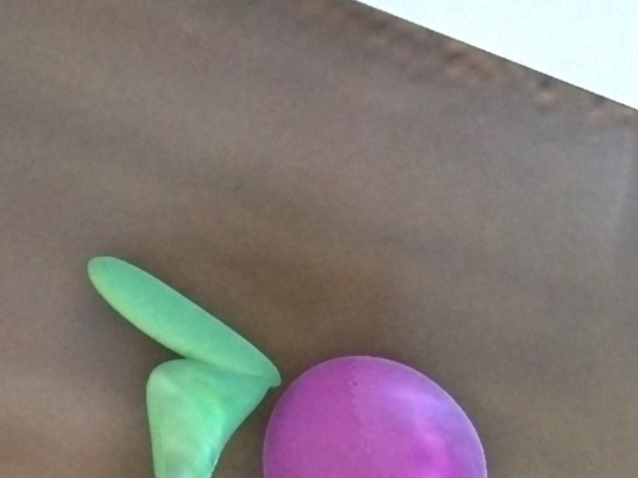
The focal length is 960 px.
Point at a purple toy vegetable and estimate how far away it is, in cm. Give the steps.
Position in the image: (410, 467)
Edges: (262, 458), (484, 458)
Span in the image = 484 - 262 = 222 px
Actual span: about 4.9 cm
Distance = focal length * actual span / span in the image = 960 * 4.9 / 222 = 21.2 cm
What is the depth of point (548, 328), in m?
0.25
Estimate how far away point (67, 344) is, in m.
0.24
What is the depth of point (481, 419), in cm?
25.2
